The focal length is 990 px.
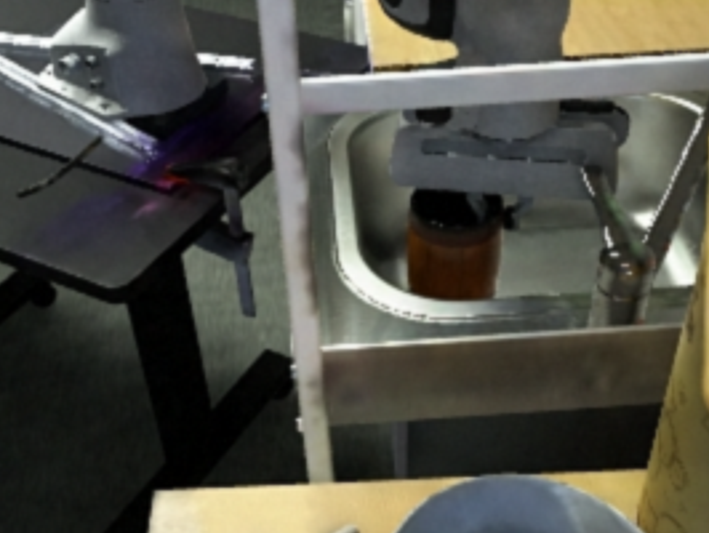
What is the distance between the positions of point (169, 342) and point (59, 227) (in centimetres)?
45.3

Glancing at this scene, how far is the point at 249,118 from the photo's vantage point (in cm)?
129.0

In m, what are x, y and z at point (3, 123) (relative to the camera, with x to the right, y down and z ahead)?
(-0.452, -0.183, 1.302)

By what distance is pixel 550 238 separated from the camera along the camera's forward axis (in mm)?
1204

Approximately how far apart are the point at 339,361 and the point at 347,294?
15.1 centimetres

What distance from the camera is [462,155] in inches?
34.26

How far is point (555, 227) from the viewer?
4.004ft

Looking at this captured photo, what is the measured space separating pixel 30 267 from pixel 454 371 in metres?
0.556

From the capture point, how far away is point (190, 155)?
1226mm

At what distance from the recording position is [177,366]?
160.2 centimetres

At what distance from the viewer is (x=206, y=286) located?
234.1 centimetres

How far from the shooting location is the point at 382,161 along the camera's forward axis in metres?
1.180

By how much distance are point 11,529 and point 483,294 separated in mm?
1247

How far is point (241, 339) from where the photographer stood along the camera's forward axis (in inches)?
86.42

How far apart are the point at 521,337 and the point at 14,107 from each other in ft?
2.813

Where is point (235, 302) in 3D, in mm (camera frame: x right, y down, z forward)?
(-273, 85, 2293)

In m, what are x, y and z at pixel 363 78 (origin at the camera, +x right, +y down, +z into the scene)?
(0.006, -0.113, 0.606)
